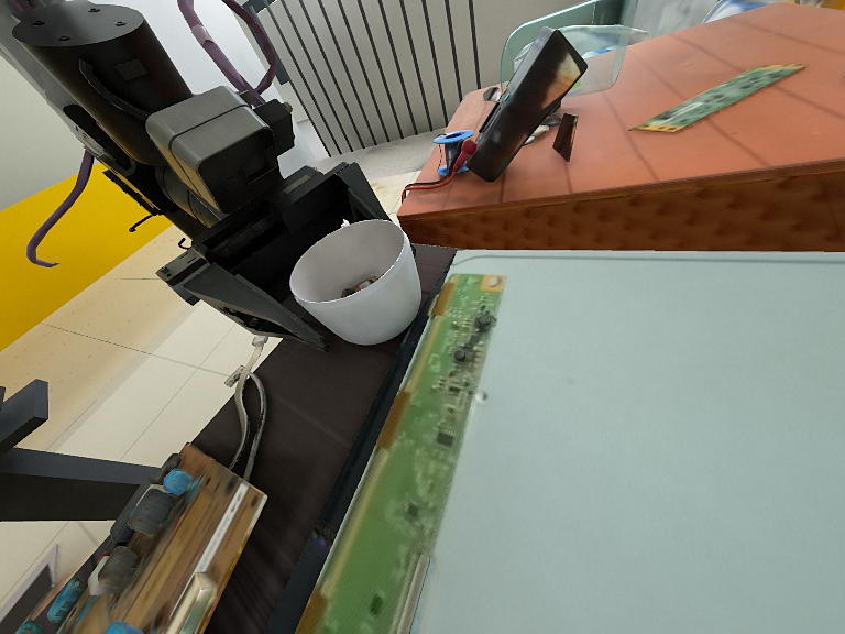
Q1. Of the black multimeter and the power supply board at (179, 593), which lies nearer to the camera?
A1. the power supply board

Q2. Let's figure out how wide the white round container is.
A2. 70 millimeters

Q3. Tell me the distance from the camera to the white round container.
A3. 179 millimeters

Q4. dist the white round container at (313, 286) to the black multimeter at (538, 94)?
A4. 245 millimeters

